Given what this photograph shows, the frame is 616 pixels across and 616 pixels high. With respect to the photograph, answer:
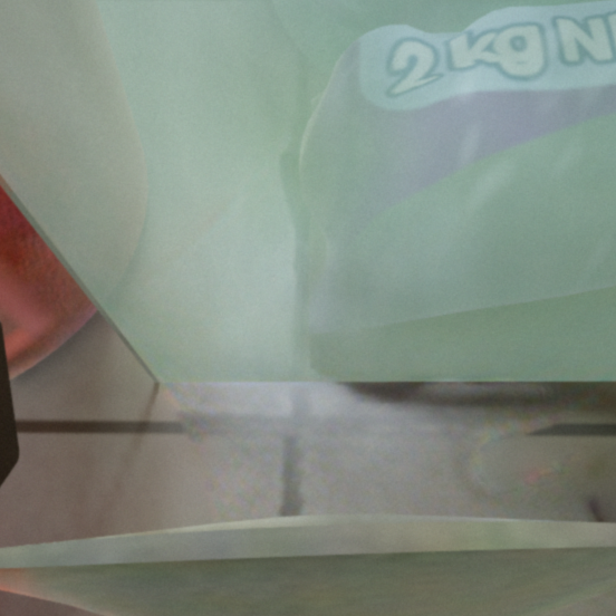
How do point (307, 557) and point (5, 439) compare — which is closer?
point (307, 557)

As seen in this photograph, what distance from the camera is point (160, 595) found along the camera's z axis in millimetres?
69

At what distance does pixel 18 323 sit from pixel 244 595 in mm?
401

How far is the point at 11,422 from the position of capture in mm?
84

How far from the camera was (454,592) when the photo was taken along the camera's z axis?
2.78 inches

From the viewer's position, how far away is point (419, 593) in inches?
2.78

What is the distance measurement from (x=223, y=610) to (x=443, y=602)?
1.9 cm

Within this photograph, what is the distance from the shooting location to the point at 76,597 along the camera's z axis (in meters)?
0.071

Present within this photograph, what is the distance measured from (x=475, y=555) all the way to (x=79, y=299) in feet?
1.447

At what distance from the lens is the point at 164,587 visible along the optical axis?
6.6 centimetres

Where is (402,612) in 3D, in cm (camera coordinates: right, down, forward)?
(0.8, 2.7, 7.7)

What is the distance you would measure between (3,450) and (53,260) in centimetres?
35.8

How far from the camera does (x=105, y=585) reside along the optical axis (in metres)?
0.065

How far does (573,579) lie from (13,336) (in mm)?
420

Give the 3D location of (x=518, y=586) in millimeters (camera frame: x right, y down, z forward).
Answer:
(17, 23, 70)

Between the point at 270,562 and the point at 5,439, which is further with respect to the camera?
the point at 5,439

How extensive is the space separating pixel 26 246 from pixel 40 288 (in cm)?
4.1

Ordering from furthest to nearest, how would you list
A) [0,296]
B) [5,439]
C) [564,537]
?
[0,296]
[5,439]
[564,537]

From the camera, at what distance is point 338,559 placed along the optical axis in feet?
0.198

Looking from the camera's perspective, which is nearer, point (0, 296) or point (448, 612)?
point (448, 612)

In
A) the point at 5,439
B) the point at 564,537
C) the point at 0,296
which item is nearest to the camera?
the point at 564,537

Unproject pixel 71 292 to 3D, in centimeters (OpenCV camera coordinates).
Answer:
(-12.7, -0.8, 46.5)

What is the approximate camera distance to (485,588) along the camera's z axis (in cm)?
7.0
